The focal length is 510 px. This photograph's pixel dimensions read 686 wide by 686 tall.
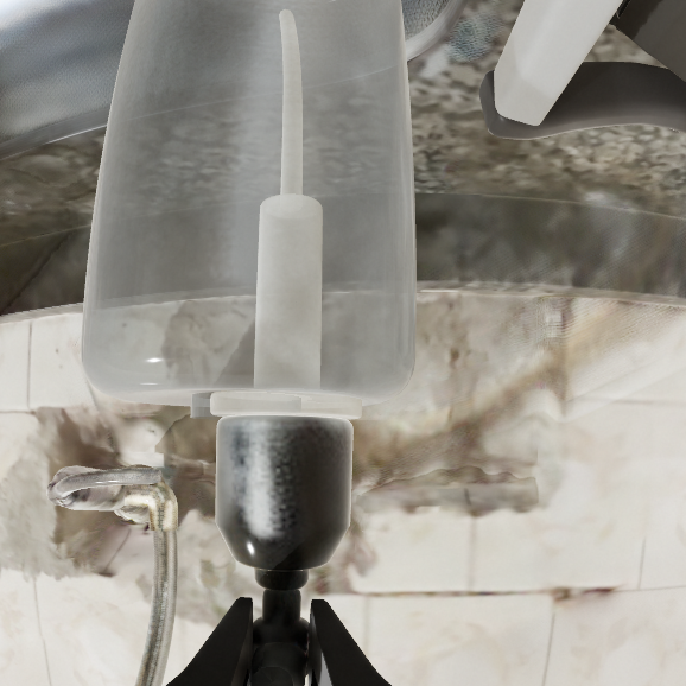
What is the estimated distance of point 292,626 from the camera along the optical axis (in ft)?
0.308

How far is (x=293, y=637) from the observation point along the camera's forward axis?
0.091m

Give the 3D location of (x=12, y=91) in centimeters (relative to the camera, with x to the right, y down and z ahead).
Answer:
(-22.5, -19.6, 28.5)

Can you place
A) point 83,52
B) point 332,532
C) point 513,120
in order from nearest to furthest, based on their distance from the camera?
point 332,532 < point 513,120 < point 83,52

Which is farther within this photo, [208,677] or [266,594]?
[266,594]

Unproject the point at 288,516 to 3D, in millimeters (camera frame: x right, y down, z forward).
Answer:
(-10, 31, 88)

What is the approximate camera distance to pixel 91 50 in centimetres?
28.0

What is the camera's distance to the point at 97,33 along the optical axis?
28.1cm

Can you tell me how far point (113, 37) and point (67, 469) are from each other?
0.965 feet

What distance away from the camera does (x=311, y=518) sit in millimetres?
89

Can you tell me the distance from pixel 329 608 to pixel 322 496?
0.023 metres

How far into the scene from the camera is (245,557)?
91mm

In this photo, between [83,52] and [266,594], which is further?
[83,52]

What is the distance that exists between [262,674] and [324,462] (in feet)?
0.132

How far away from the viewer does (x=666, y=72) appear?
140mm

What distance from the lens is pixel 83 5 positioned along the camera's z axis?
285 mm
